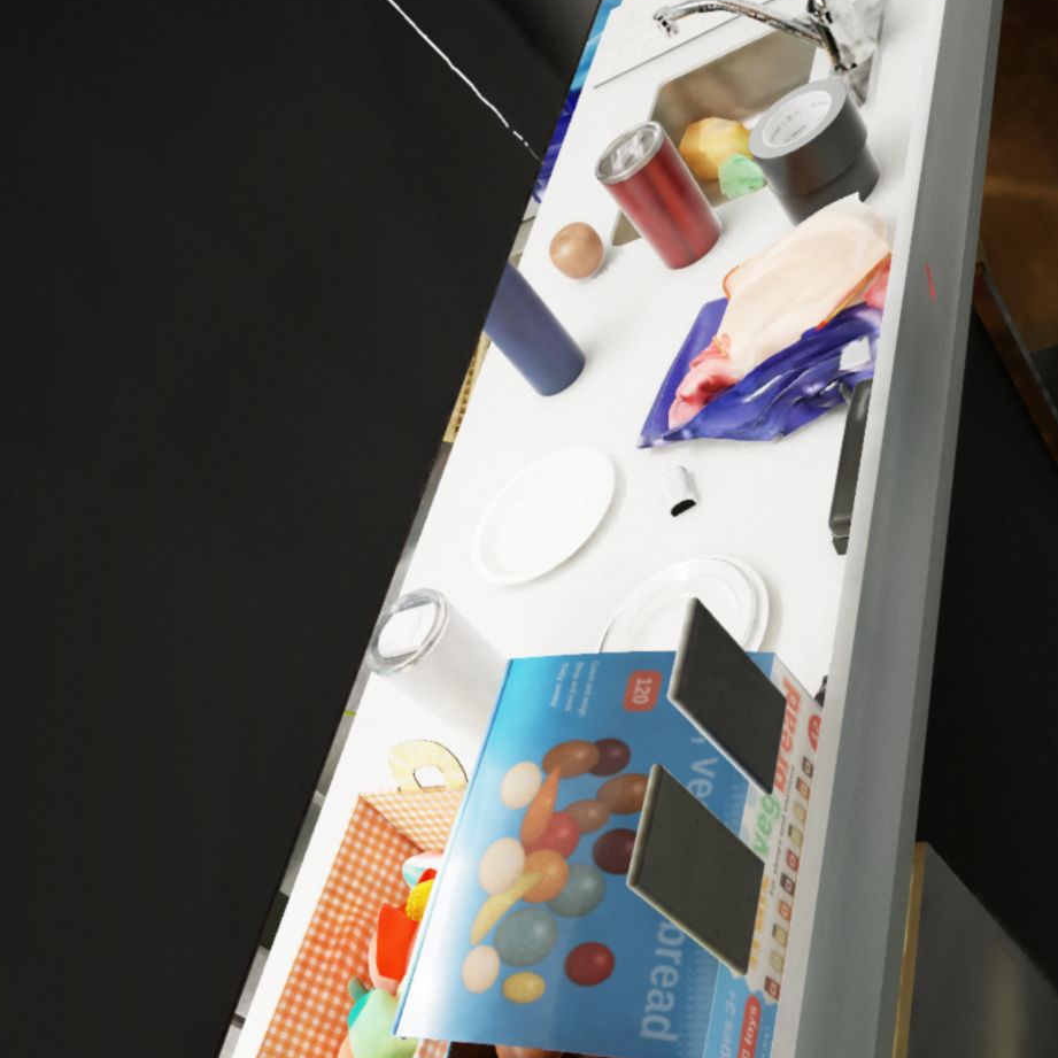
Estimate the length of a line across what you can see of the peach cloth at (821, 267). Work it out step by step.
Physical span ≈ 19.0 cm
Edges: (713, 340), (885, 226)
Span in pixels = √((885 − 713)² + (340 − 226)²) = 206 px
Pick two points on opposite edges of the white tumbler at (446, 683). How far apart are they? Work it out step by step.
Physical span ≈ 8.1 cm
Edges: (424, 708), (487, 639)
Span in pixels = √((487 − 424)² + (708 − 639)²) = 93 px
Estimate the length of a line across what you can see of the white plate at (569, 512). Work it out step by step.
Physical span ≈ 18.0 cm
Edges: (481, 577), (604, 453)
Span in pixels = √((604 − 481)² + (577 − 453)²) = 175 px
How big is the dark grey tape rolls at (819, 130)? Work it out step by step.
Physical span ≈ 11.1 cm
Edges: (759, 167), (856, 108)
Span in pixels = √((856 − 759)² + (167 − 108)²) = 114 px
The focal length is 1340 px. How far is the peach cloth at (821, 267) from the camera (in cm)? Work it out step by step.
Depth = focal length × physical span / span in pixels = 1340 × 19.0 / 206 = 123.6 cm
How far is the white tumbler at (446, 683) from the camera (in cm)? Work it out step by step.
Depth = focal length × physical span / span in pixels = 1340 × 8.1 / 93 = 116.7 cm
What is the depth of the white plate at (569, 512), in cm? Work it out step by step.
Depth = focal length × physical span / span in pixels = 1340 × 18.0 / 175 = 137.8 cm
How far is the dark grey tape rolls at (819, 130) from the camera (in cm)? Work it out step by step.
Depth = focal length × physical span / span in pixels = 1340 × 11.1 / 114 = 130.5 cm
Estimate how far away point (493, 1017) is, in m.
0.79
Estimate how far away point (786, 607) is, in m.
1.14
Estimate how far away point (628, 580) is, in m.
1.27
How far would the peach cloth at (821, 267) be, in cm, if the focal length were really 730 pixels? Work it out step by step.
Depth = focal length × physical span / span in pixels = 730 × 19.0 / 206 = 67.3 cm
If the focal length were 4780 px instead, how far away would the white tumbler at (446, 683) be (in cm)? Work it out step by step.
Depth = focal length × physical span / span in pixels = 4780 × 8.1 / 93 = 416.3 cm
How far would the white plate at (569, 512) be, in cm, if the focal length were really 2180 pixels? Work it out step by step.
Depth = focal length × physical span / span in pixels = 2180 × 18.0 / 175 = 224.2 cm
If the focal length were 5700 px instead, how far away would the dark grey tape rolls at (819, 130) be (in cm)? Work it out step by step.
Depth = focal length × physical span / span in pixels = 5700 × 11.1 / 114 = 555.0 cm
